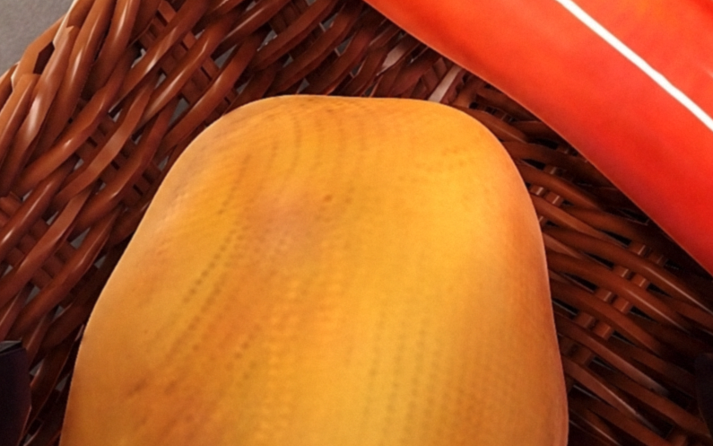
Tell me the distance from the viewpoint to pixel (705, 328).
about 13 centimeters
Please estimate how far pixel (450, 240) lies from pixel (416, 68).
about 7 centimeters
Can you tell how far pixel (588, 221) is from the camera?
about 15 centimeters
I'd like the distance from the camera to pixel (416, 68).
about 16 centimeters
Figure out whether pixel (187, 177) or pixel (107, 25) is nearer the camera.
pixel (187, 177)
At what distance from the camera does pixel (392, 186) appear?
about 10 centimeters
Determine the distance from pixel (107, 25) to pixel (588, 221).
about 8 centimeters
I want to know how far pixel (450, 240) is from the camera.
about 9 centimeters
